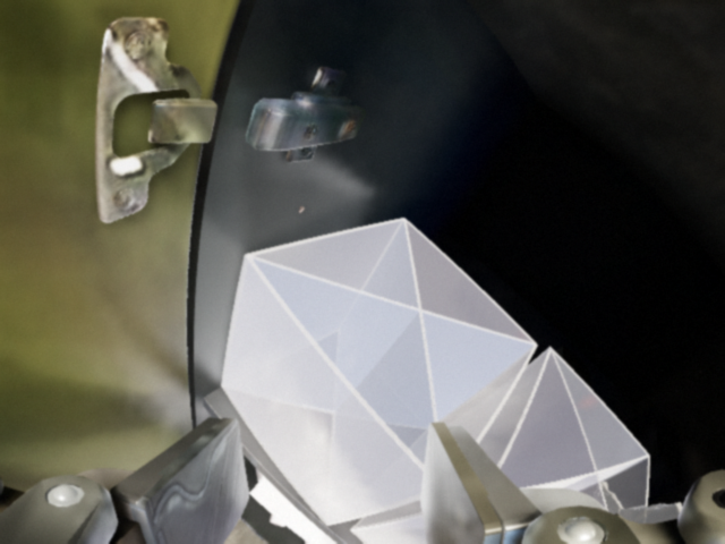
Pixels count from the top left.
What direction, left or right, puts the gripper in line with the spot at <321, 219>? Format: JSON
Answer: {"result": "left"}
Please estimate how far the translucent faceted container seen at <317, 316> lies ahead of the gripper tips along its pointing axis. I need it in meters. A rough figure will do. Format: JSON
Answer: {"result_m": 0.13}
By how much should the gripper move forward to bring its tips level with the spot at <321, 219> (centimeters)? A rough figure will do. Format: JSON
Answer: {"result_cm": 14}
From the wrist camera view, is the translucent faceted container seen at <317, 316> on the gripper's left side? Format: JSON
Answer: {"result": true}
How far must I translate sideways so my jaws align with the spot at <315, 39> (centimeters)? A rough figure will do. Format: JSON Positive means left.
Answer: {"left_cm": 1}
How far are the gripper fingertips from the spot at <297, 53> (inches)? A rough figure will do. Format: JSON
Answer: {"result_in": 5}
